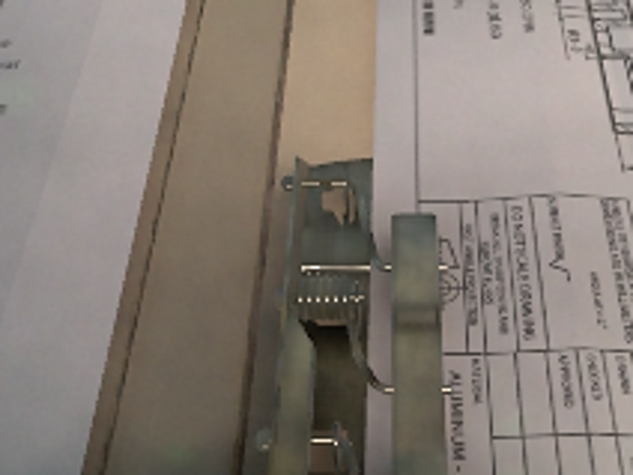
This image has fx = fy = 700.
| distance the surface at (524, 126) to the surface at (132, 395) | 0.085 metres |
| spatial distance the surface at (431, 73) to the surface at (467, 82) | 0.008 metres |
| the surface at (506, 294) depth (from camera) | 0.113 metres |
| depth at the surface at (100, 419) | 0.112 metres |
